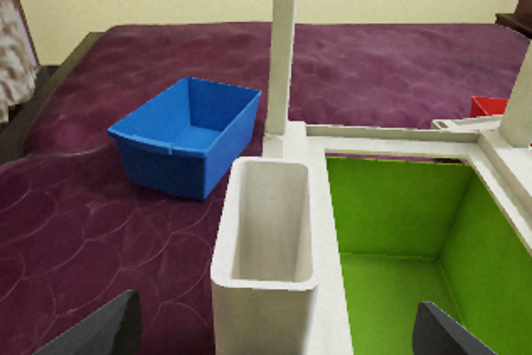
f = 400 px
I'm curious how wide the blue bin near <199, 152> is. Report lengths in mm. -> Around 320 mm
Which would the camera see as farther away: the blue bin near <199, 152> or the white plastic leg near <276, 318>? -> The blue bin
